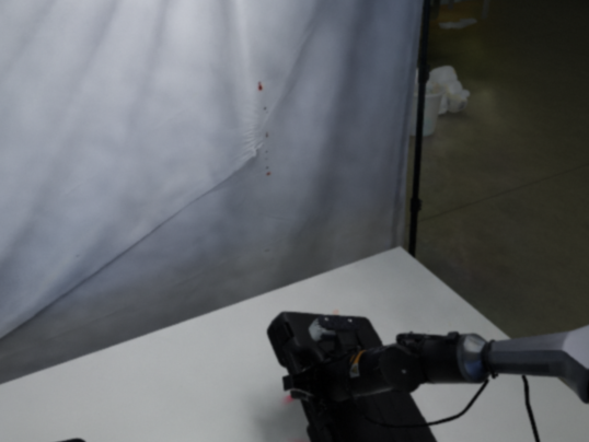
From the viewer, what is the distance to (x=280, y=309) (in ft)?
4.048

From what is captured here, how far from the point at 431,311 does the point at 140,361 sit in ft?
2.064

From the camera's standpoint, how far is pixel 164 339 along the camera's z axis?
1.154m

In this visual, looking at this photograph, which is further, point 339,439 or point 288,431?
point 288,431

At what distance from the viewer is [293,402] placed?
102.5 centimetres

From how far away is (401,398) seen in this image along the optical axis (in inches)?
36.54

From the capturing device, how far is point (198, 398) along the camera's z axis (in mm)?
1029

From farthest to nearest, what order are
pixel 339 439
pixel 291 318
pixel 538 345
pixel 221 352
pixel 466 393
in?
pixel 221 352 > pixel 466 393 > pixel 291 318 > pixel 339 439 > pixel 538 345

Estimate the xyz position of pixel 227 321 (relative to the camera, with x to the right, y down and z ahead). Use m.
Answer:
(-0.148, 0.221, 1.201)

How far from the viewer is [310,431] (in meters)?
0.827

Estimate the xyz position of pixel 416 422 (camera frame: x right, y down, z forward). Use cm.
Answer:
(19.6, 32.7, 90.3)

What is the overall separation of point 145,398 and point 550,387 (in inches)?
29.80

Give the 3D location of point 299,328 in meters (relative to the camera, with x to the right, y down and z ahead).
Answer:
(0.007, 0.181, 0.922)

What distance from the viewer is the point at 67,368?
1.088m

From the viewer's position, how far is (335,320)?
0.814m

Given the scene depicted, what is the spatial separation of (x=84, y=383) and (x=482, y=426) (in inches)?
29.13

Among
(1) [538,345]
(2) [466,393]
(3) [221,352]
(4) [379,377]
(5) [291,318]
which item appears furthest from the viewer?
(3) [221,352]

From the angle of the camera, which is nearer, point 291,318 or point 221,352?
point 291,318

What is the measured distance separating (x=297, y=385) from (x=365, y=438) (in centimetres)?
14.0

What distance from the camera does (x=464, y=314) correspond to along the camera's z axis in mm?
1221

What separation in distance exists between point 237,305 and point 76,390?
37.7 cm

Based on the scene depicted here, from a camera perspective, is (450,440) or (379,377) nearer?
(379,377)

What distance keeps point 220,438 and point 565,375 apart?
60.5cm
